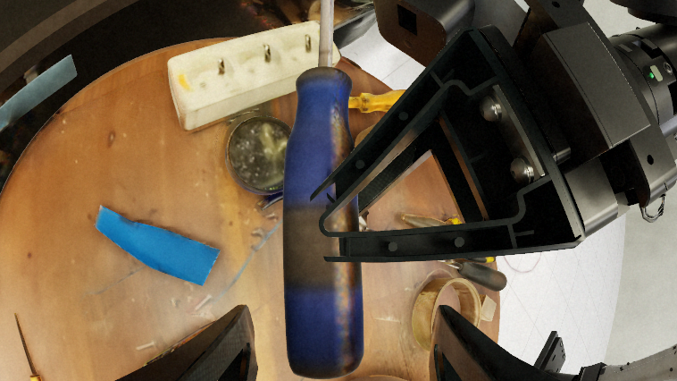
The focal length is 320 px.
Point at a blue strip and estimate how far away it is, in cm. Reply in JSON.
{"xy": [152, 253], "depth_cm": 20.4}
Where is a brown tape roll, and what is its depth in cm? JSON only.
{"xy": [438, 284], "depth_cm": 32.1}
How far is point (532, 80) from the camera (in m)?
0.073
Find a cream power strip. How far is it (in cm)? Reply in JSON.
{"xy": [207, 71], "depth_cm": 22.3}
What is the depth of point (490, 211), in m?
0.084
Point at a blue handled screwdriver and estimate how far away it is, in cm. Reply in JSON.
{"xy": [312, 313], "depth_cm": 9.0}
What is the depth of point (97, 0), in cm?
17.5
